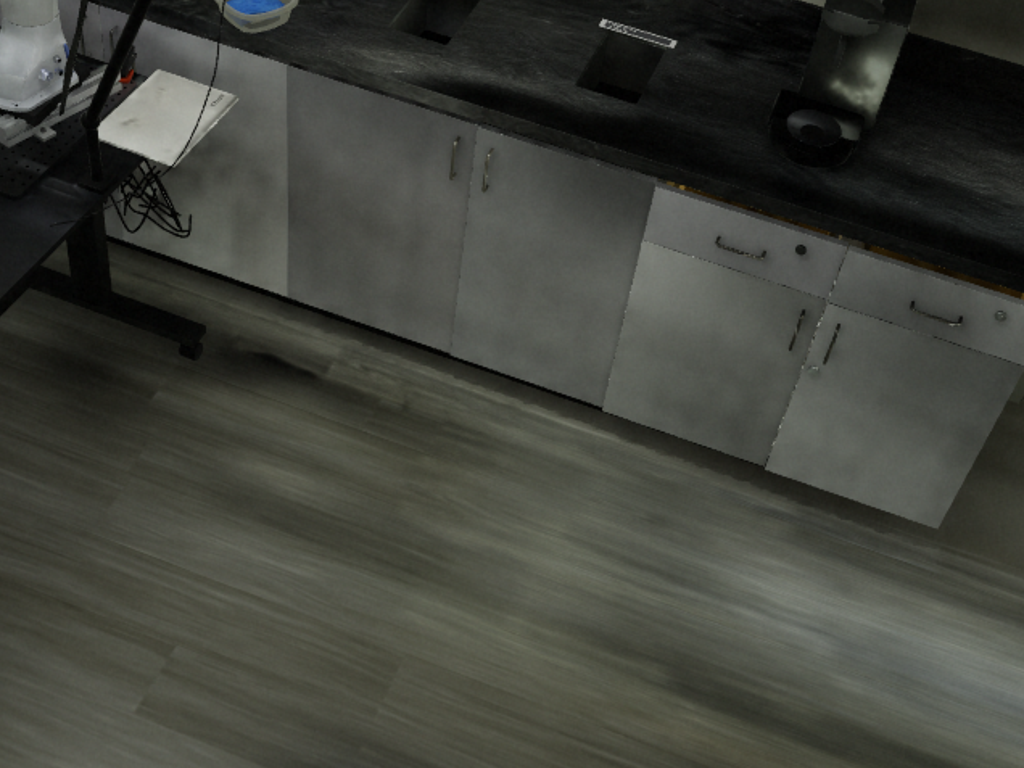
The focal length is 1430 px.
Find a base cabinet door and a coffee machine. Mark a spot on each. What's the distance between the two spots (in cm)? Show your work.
Base cabinet door: pixel (894, 406), depth ≈ 318.5 cm
Coffee machine: pixel (849, 20), depth ≈ 292.1 cm
Offset in the image plane ≈ 81.1 cm
Depth offset = 318.5 − 292.1 = 26.4 cm
Total distance = √(offset in the image plane² + depth offset²) = √(81.1² + 26.4²) = 85.3 cm
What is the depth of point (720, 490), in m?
3.54
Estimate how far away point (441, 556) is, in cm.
330.3
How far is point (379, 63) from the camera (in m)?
3.11
